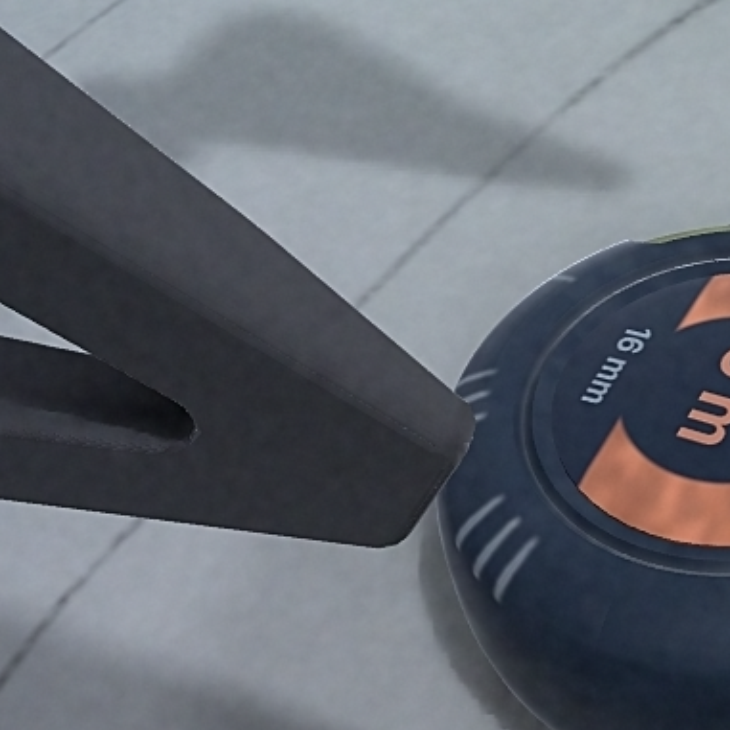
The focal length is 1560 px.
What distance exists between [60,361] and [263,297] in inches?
0.84

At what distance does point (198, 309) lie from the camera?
82 millimetres

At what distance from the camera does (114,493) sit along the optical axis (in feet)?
0.328

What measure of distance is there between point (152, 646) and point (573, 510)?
2.71 inches

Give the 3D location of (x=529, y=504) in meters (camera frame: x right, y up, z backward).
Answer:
(0.017, -0.014, -0.157)

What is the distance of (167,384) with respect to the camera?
0.088m

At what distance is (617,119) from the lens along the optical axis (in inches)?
9.88

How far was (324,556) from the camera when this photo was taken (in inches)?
7.99

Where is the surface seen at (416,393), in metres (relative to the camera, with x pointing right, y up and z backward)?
(0.003, -0.002, -0.088)

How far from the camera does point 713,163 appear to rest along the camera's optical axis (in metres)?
0.238

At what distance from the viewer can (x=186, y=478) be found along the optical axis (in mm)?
96

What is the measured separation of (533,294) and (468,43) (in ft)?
0.346

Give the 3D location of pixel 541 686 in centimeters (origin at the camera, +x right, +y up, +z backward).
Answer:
(1.8, -3.3, -15.7)

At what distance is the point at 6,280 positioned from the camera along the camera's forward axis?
0.273ft

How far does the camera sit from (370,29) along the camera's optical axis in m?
0.285

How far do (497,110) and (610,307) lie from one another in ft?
0.303
